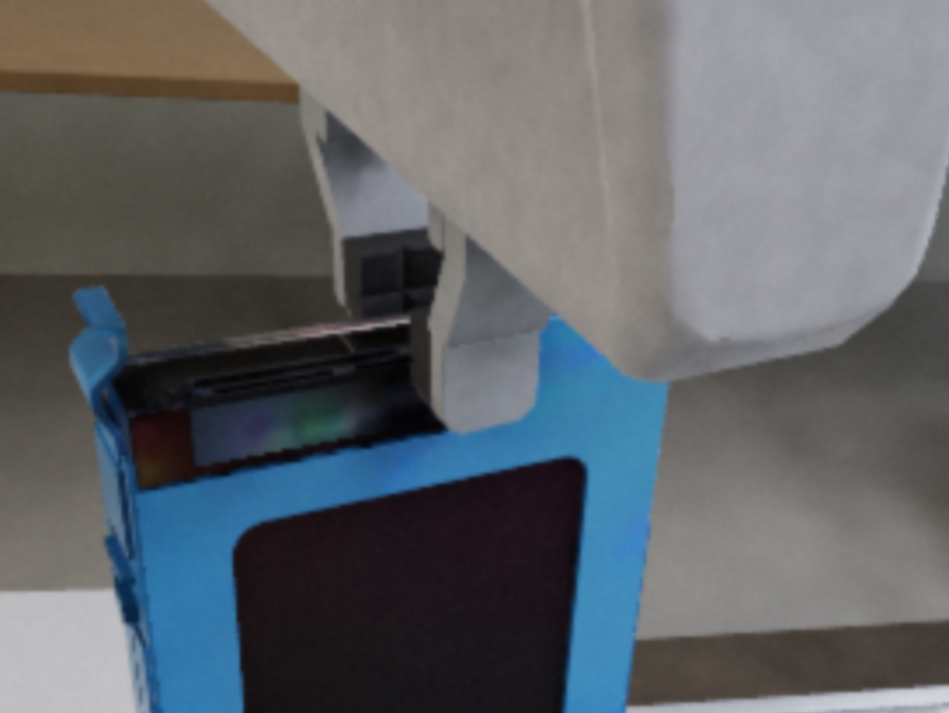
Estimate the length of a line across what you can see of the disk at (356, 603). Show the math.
Real size ≈ 10.7 cm
Opposite edges: (125, 641), (646, 556)
Size in pixels = sqrt((646 - 125)^2 + (641 - 556)^2) = 528 px
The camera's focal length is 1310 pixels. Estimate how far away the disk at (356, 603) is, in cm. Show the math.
Distance = focal length * real size / size in pixels = 1310 * 10.7 / 528 = 26.5 cm
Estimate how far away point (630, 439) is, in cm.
26.5
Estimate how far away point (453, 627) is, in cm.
26.9
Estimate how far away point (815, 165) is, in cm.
13.4
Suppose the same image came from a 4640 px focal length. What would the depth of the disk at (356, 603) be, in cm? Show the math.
Distance = focal length * real size / size in pixels = 4640 * 10.7 / 528 = 94.0 cm
